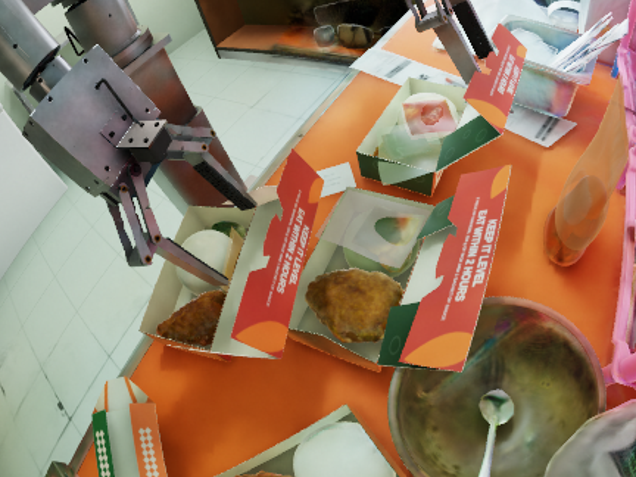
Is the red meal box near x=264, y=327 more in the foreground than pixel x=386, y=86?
Yes
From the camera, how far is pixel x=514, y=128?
457 millimetres or so.
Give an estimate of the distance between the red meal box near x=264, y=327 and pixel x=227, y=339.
87 millimetres or so.
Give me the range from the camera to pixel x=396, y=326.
296 millimetres from the camera.
